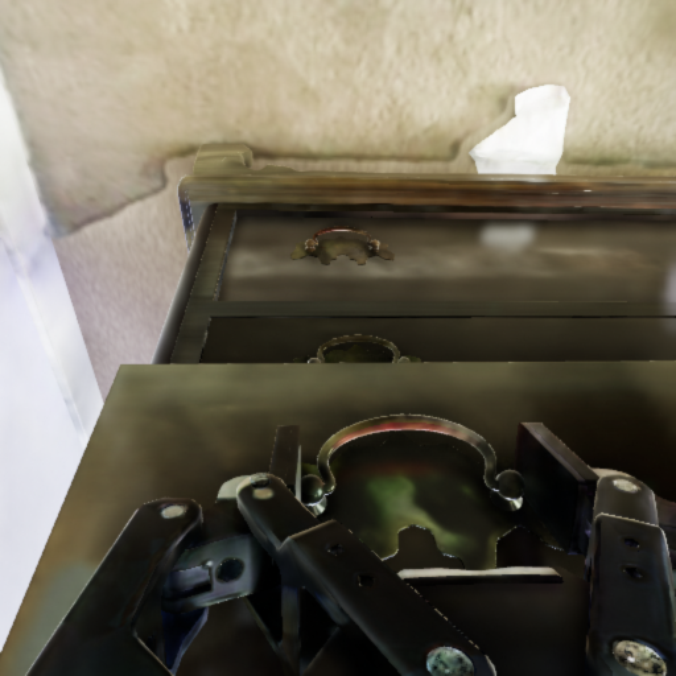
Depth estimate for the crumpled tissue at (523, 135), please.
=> 60.8 centimetres
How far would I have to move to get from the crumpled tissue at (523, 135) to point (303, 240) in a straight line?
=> 31.3 centimetres
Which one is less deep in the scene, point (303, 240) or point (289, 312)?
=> point (289, 312)
